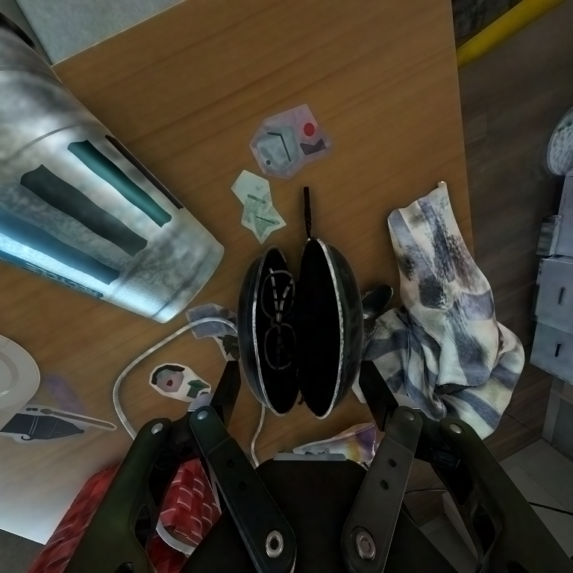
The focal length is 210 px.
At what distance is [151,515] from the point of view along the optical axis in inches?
3.15

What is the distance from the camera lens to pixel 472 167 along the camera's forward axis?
1214 millimetres

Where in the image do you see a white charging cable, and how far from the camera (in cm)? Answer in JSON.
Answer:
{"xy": [123, 420], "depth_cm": 18.4}

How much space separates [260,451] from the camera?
27.0 centimetres

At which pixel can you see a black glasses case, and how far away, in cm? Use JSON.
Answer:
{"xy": [323, 331], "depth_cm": 20.2}

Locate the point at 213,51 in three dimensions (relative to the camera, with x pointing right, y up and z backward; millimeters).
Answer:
(-47, 153, -135)

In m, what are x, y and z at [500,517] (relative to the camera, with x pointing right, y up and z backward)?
(0.070, -0.075, -0.067)

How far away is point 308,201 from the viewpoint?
168 millimetres

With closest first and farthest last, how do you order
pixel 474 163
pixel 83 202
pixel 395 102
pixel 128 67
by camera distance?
pixel 83 202 < pixel 128 67 < pixel 395 102 < pixel 474 163

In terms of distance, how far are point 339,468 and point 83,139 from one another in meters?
0.171

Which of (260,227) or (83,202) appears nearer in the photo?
(83,202)

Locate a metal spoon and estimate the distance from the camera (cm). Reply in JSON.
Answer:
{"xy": [378, 297], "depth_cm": 22.1}

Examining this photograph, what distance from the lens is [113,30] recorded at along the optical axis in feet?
1.535

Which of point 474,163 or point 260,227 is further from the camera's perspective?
point 474,163

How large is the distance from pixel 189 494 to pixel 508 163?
2.019 meters

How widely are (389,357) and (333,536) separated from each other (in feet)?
0.642

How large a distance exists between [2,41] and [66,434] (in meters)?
0.290

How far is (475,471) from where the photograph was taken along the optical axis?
7.9 centimetres

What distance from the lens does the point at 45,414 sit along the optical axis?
0.627 feet

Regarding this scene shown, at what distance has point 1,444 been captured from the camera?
192 millimetres
